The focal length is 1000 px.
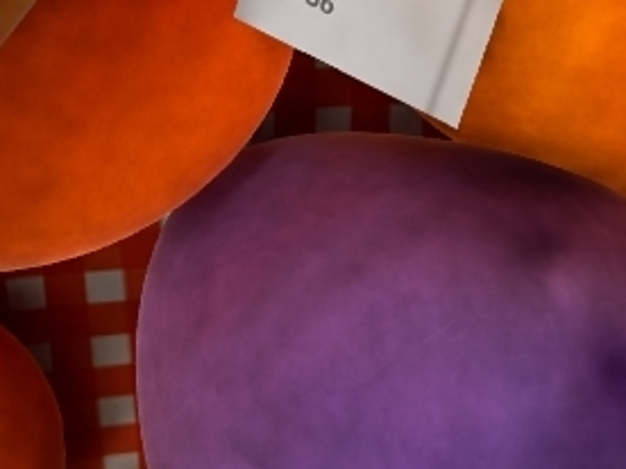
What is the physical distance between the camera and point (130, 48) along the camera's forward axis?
0.068 meters

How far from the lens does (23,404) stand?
12.0 cm

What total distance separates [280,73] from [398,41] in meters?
0.012

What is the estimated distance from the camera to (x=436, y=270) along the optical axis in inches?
3.34

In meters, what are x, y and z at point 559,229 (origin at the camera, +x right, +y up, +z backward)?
(0.022, 0.000, -0.087)

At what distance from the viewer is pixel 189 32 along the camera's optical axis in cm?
7.1

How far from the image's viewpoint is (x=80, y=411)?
0.148 meters

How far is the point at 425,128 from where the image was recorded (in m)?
0.137

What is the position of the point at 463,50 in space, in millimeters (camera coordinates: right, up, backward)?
(12, 15, -80)

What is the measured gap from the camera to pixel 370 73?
0.077 meters

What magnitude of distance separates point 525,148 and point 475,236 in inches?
0.55

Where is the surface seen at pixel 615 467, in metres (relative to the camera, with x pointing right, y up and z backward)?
(0.025, -0.019, -0.083)

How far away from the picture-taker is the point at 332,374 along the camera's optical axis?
0.082 metres

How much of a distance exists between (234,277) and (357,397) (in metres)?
0.017

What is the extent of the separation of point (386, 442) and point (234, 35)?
0.034m

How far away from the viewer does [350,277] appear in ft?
0.280
